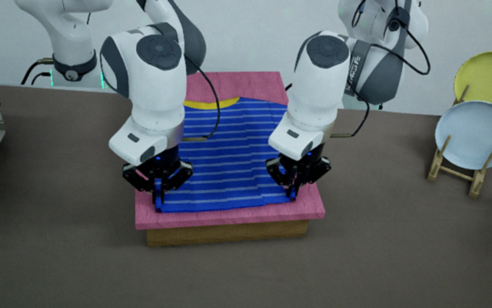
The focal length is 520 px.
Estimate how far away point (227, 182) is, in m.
1.09
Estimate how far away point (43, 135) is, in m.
1.30
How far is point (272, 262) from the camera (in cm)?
110.1
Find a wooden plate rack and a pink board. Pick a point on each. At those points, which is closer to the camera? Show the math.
Wooden plate rack: at (477, 184), depth ≈ 126.8 cm
Pink board: at (297, 221), depth ≈ 111.4 cm
Comparison: 111.4 < 126.8
Closer to the camera: pink board
